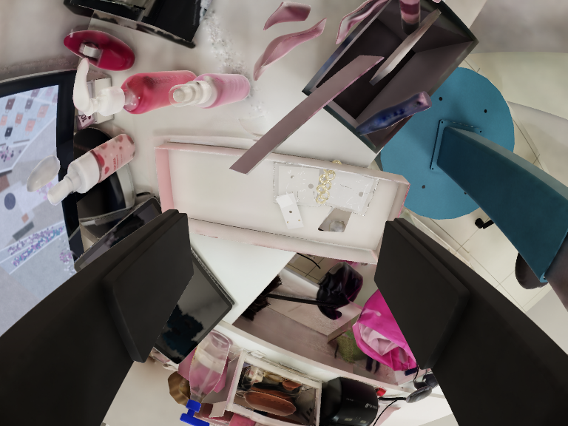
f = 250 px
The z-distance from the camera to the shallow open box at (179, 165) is 32.7 centimeters.
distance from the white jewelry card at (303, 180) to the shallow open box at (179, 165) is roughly 17.4 centimeters
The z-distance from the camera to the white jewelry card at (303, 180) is 30.8 centimeters.
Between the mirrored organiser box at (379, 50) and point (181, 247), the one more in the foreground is point (181, 247).
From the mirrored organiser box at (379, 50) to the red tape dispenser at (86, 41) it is 37.9 centimeters.
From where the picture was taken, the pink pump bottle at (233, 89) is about 21.5 centimeters away.
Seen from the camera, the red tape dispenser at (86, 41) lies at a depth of 21.4 centimeters.
